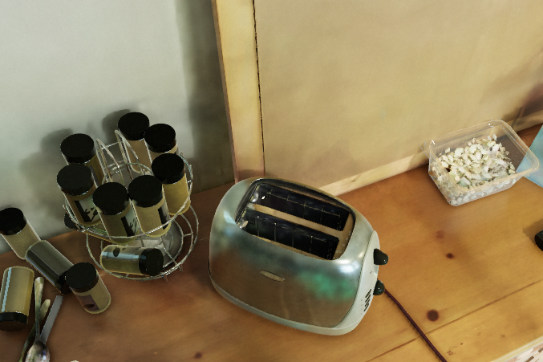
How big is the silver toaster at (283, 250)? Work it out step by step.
Physical size ≈ 27.5 cm
Opposite edges: (211, 227), (384, 284)
Size in the image = √((384 − 211)² + (284 − 227)²) = 182 px
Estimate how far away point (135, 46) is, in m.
0.711
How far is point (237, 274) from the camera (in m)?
0.764
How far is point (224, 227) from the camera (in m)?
0.734
